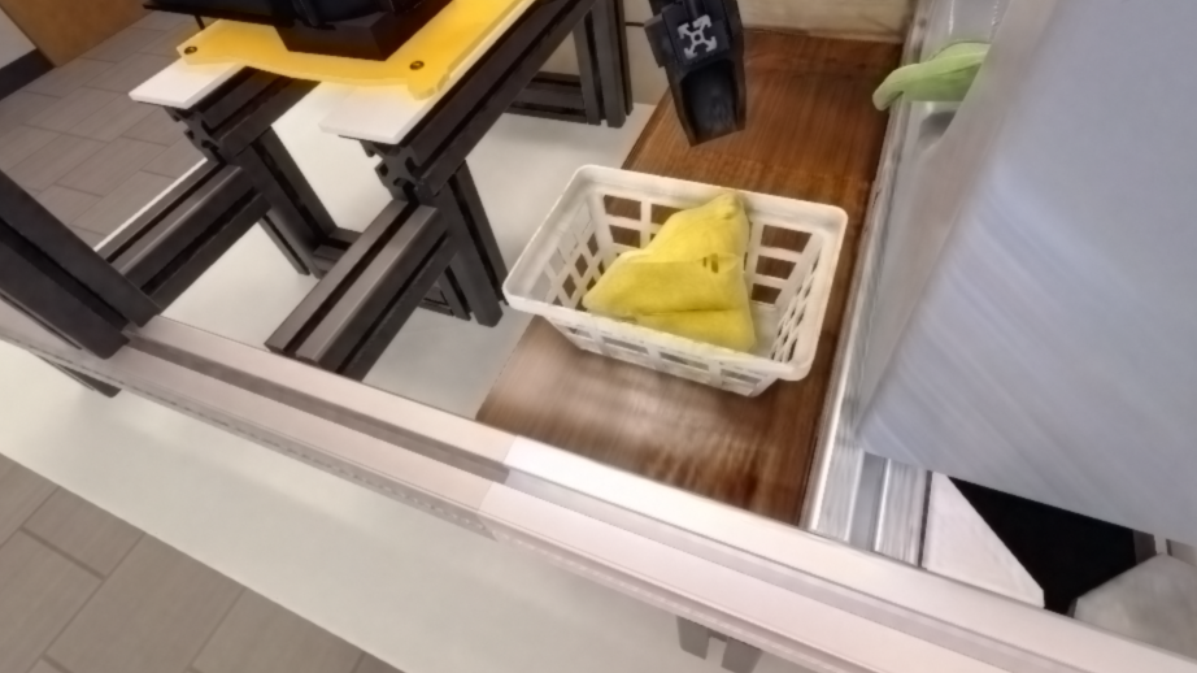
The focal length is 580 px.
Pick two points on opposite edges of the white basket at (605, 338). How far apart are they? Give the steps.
Physical size: about 14.8 cm
Opposite edges: (532, 238), (825, 309)
Size in the image = sqrt((825 - 532)^2 + (309 - 238)^2) = 301 px
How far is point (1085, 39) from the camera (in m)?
0.10
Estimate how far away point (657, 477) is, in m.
0.28
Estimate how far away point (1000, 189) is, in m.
0.13
